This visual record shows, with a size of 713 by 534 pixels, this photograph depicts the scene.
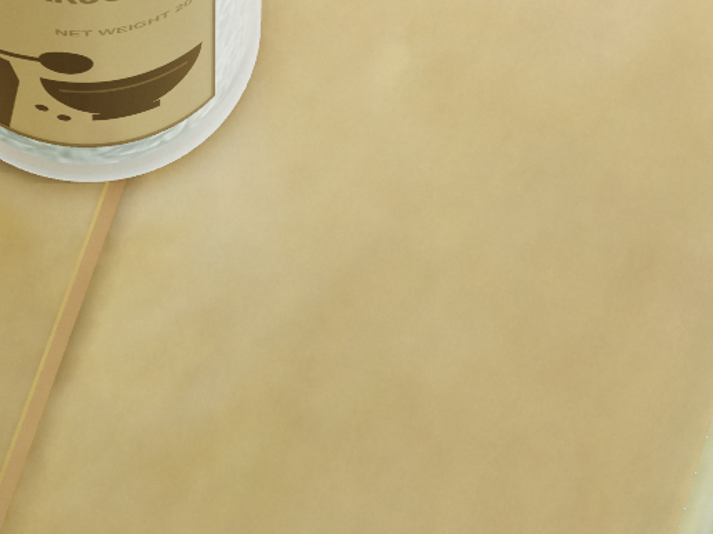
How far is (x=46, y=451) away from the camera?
2.140ft

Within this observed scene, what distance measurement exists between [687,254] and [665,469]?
29 mm

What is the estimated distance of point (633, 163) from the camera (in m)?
0.669

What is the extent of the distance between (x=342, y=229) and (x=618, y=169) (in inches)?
1.43

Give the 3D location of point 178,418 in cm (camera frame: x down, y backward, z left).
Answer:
(1.9, -65.4, 2.2)

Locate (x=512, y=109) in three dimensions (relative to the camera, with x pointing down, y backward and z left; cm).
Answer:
(-2.0, -67.1, -2.0)

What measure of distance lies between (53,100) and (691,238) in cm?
8.6

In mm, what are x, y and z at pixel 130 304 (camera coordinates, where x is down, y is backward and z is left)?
(5, -660, 29)

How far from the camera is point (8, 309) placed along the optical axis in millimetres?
659

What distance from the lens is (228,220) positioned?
0.664 m

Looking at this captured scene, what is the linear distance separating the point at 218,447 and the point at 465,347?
1.34 inches

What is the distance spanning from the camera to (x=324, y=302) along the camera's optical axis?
0.661 meters

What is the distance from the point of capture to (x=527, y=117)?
671 millimetres

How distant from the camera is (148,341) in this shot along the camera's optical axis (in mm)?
658

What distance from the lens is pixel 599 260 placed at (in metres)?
0.664

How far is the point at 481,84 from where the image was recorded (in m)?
0.672

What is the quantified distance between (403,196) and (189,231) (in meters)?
0.028
